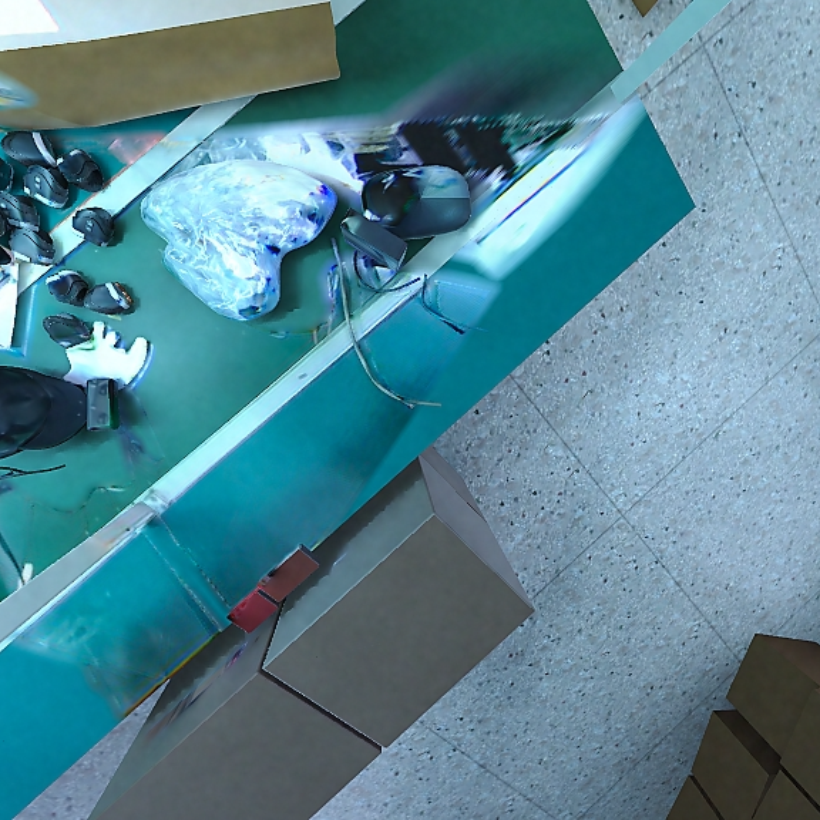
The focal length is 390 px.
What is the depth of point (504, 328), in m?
0.92
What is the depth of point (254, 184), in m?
0.70
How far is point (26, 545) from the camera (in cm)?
79.5
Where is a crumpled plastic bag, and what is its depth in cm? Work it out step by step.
Position in the image: (229, 256)
Opposite edges: (187, 287), (266, 161)
Apparent size = sqrt((266 - 187)^2 + (287 - 161)^2) = 149 px
Actual size ≈ 27.9 cm
Depth = focal length * actual size / apparent size = 390 * 27.9 / 149 = 73.0 cm
